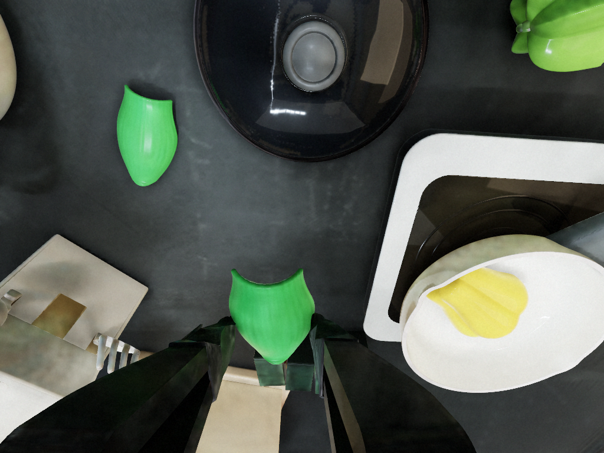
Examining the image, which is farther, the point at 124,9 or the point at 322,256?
the point at 322,256

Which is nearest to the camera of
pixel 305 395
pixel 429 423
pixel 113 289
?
pixel 429 423

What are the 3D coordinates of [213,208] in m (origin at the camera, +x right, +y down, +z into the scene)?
(-0.060, -0.012, 0.216)

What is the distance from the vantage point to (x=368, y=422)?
61 millimetres

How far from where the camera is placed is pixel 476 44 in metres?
0.164

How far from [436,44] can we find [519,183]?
3.31 inches

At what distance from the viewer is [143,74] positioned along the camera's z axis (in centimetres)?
17.2

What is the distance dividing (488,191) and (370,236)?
81 mm

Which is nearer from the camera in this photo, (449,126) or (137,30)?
(137,30)

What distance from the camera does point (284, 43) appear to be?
148 mm

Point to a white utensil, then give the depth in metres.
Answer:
(102,339), 0.166 metres

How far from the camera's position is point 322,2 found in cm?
14.1

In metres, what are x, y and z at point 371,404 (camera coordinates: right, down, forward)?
(0.015, 0.037, 0.067)

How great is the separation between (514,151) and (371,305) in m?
0.123

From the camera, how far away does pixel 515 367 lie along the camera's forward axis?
0.216 m

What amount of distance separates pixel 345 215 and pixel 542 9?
0.454ft

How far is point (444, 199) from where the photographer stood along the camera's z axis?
0.567ft

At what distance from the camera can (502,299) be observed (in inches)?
7.16
